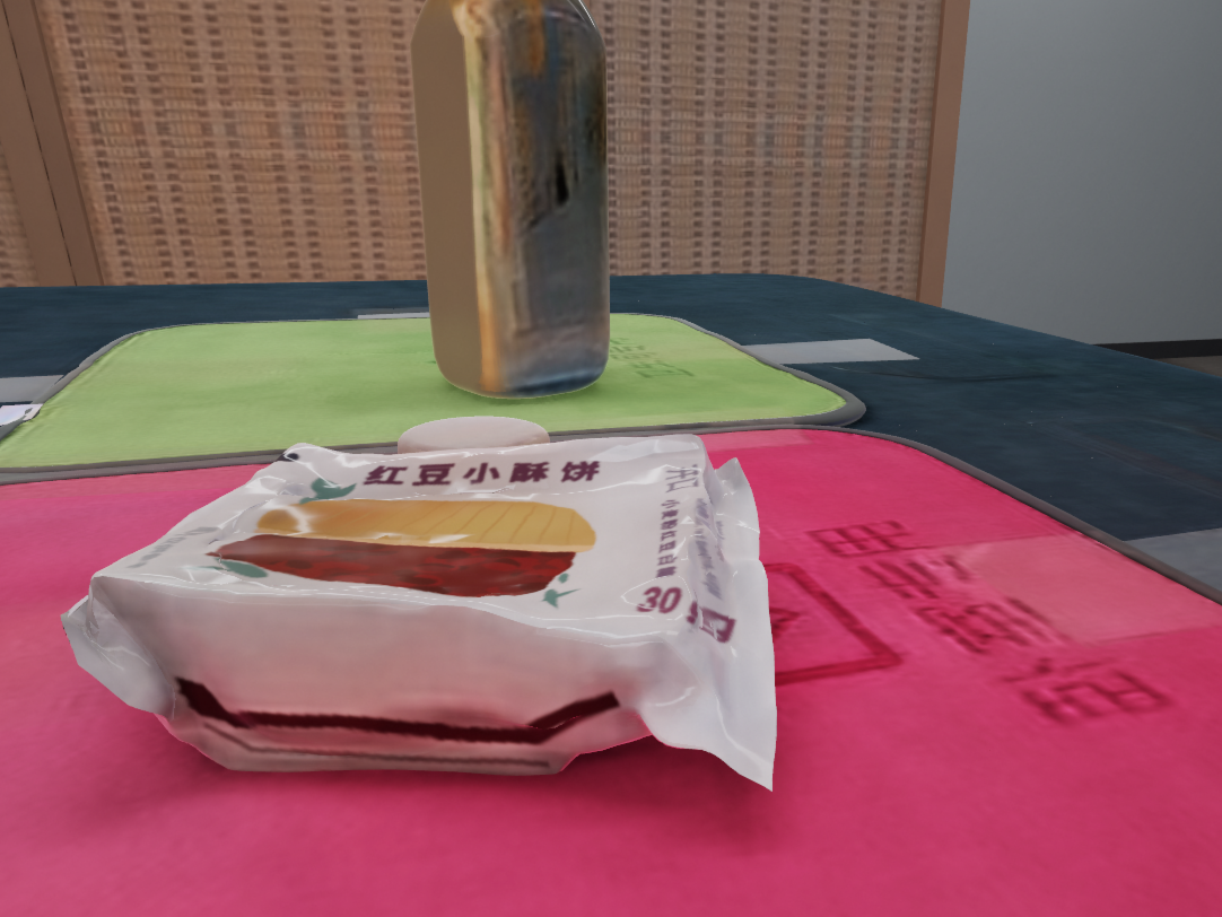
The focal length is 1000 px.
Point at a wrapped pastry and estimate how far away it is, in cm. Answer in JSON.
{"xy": [420, 642], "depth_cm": 13.5}
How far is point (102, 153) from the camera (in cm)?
103.4
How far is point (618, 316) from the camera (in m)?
0.600
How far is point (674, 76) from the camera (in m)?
1.079
